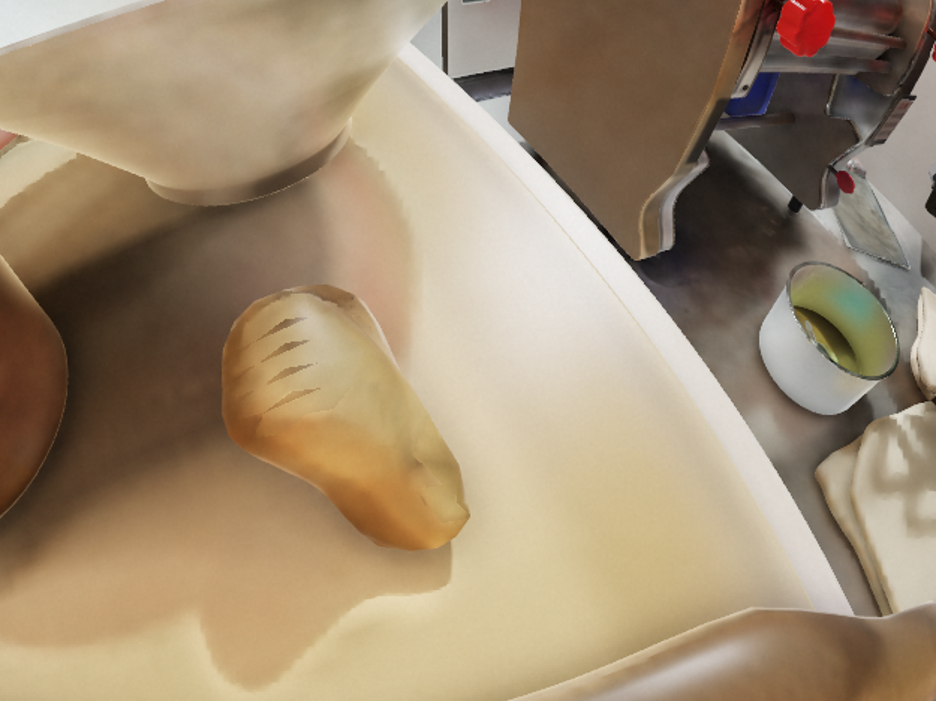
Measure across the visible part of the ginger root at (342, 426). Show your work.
Physical size ≈ 2.6 cm
Opposite edges: (274, 465), (411, 387)
Apparent size = √((411 − 274)² + (465 − 387)²) = 158 px
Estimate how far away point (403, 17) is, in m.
0.09
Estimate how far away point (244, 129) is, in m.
0.11
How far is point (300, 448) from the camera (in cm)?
8.2
